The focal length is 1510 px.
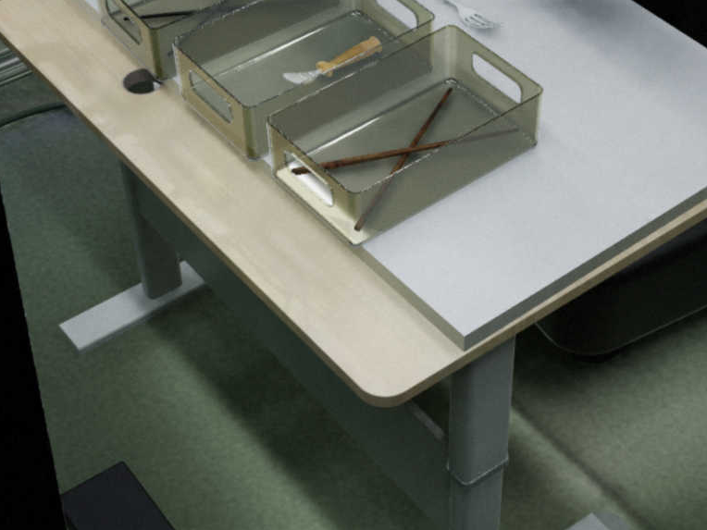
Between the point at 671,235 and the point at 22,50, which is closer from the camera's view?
the point at 671,235

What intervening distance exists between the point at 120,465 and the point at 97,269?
41.8 cm

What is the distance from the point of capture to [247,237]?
1583mm

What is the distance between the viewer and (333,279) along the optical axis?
1536mm

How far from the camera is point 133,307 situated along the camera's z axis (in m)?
2.315

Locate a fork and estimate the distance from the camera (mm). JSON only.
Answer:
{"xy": [467, 15], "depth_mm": 1807}

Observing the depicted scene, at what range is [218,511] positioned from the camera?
6.795 ft

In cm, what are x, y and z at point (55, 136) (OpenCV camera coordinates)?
(-51.6, -22.3, 261.9)

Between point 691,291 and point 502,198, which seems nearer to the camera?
point 502,198

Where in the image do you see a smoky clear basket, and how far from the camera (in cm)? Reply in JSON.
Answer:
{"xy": [399, 101], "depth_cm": 168.7}

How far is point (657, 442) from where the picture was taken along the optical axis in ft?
7.070

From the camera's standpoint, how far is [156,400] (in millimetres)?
2208

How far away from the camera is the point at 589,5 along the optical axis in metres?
1.818

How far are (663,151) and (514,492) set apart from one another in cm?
64.8

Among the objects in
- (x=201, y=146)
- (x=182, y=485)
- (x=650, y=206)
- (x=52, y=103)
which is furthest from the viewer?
(x=52, y=103)

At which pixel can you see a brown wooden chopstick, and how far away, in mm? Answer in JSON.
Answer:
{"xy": [380, 154], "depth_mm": 1616}

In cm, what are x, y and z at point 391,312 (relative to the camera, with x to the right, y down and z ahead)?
(3.8, 4.7, 150.2)

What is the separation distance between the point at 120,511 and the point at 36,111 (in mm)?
894

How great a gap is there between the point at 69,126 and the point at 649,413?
1.124 meters

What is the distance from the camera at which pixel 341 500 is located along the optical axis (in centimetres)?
208.3
